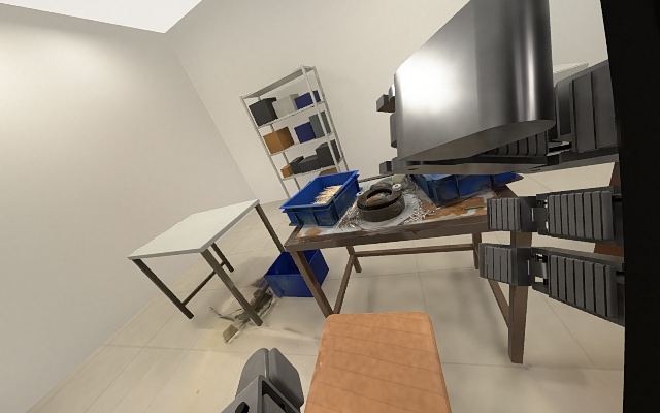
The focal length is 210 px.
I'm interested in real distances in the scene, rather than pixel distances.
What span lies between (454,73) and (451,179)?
0.843 meters

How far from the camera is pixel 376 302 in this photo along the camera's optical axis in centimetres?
145.7

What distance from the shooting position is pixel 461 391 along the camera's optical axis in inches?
36.40

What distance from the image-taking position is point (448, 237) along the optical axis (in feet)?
5.742

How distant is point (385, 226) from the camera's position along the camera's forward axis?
0.820 m

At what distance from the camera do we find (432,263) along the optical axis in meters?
1.576

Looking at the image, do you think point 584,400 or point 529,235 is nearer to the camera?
point 529,235

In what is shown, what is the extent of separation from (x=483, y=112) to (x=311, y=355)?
5.160 feet

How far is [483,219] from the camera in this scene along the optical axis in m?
0.665

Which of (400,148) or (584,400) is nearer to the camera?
(400,148)

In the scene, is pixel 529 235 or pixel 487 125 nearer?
pixel 487 125

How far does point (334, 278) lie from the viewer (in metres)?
1.797

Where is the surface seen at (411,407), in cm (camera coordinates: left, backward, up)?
(-18.8, -47.6, -45.9)

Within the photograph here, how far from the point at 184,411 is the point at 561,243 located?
2606mm

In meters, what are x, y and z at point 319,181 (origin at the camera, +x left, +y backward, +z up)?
(0.070, -1.338, 0.162)

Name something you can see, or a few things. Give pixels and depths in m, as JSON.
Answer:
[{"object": "blue crate", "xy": [325, 214], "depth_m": 0.956}]

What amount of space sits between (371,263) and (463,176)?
121.3 cm

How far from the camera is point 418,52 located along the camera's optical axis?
0.151ft
